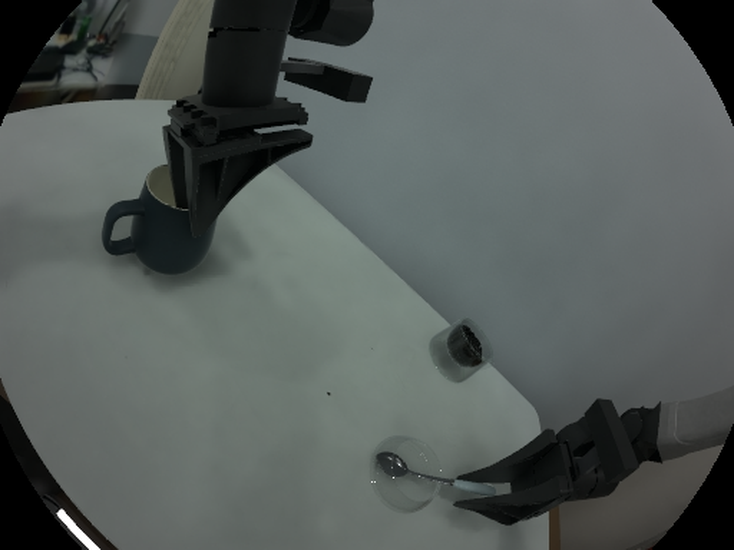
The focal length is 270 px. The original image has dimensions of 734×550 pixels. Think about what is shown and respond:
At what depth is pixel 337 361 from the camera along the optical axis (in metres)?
0.306

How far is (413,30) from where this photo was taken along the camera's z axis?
382 millimetres

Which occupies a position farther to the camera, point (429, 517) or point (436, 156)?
point (436, 156)

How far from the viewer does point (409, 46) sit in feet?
1.312

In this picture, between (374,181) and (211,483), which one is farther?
(374,181)

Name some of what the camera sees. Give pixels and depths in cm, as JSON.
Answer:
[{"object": "spoon", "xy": [488, 490], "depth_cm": 21.9}, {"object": "clear coffee cup", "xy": [450, 353], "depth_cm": 40.3}, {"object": "clear lid", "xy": [394, 491], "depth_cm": 19.9}]

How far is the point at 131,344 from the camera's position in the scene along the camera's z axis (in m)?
0.162

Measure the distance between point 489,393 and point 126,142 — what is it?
0.806m

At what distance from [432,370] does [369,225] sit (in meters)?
0.319

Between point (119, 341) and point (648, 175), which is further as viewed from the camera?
point (648, 175)

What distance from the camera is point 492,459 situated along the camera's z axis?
33.9cm

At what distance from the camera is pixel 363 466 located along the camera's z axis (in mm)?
225

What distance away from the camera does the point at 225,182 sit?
0.179m

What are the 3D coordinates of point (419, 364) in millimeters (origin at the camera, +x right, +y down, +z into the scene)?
(81, 138, 400)

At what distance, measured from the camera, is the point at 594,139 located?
0.348m

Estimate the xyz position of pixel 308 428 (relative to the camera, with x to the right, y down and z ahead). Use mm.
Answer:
(-54, 144, 224)

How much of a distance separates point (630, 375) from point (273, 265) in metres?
0.905

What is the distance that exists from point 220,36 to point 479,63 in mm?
477
